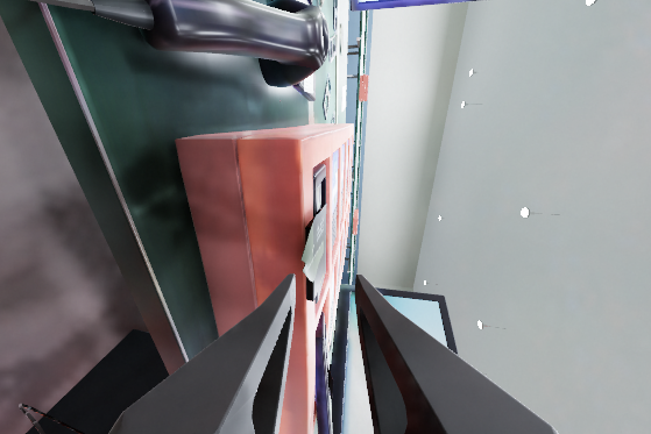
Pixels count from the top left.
How much higher or lower than the tool line is the black barcode scanner @ (191, 13), as seen by the wrist camera?
[A] 4.8 in up
[B] 4.8 in down
Answer: [A] 4.8 in up
How far do I need to slide sideways to line up with the black barcode scanner @ (191, 13)?
[A] 2.4 in to the left
[B] 2.4 in to the right
Answer: [A] 2.4 in to the left
Lateral shift needed to align the end effector with the spot at pixel (275, 20)?
[A] 1.3 in to the right
[B] 1.3 in to the left
Answer: [B] 1.3 in to the left
What's the lateral misalignment of the spot at pixel (230, 192) relative to the jaws?
[A] 2.2 in to the right
[B] 2.2 in to the left
Answer: [B] 2.2 in to the left
How far is the phone @ (323, 392) from the end effector fingertips?
[A] 6.4 in
[B] 1.4 in
[C] 2.9 in
Answer: [A] 6.4 in
